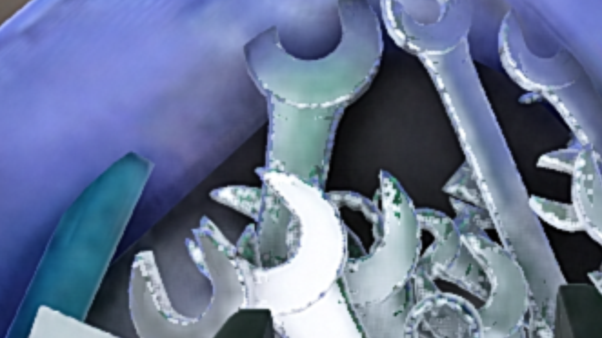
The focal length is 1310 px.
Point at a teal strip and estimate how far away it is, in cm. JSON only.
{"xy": [90, 255], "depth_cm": 35.1}
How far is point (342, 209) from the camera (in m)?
0.36
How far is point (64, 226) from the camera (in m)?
0.35
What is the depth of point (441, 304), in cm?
30.3
